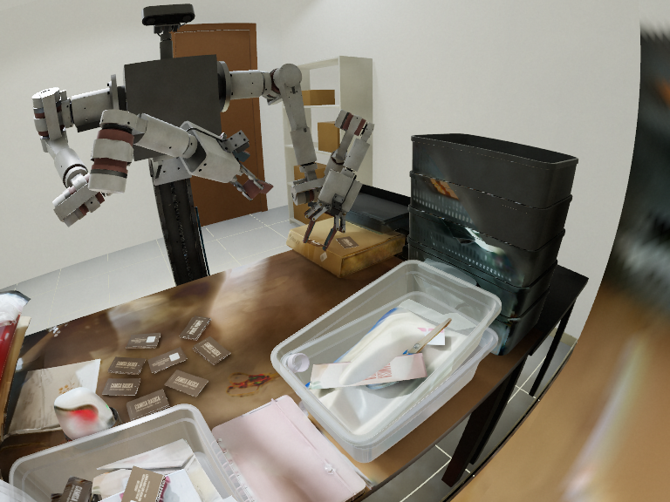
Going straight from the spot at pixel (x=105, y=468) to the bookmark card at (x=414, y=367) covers 53.6cm.
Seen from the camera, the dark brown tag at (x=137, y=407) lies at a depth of 54.5cm.
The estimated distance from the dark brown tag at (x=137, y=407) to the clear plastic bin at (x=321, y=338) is 40.3cm.
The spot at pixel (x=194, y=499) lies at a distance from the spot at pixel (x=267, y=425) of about 18.6cm.
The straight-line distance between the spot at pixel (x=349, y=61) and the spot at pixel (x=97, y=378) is 241.6cm.
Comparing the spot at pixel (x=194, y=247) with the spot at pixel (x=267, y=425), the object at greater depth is the spot at pixel (x=194, y=247).
